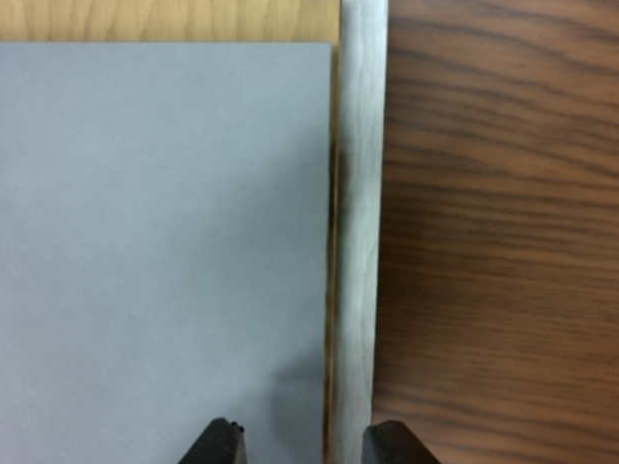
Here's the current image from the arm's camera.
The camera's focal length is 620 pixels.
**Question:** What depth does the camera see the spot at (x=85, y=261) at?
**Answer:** 11.0 cm

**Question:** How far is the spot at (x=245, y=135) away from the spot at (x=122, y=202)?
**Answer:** 2.5 cm

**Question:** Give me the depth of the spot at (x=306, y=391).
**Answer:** 11.2 cm

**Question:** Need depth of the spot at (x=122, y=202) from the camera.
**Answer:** 10.7 cm

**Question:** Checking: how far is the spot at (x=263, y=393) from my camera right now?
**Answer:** 11.3 cm

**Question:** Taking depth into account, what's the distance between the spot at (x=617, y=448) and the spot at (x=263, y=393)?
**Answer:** 19.7 cm

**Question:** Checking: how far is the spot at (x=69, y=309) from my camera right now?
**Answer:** 11.3 cm

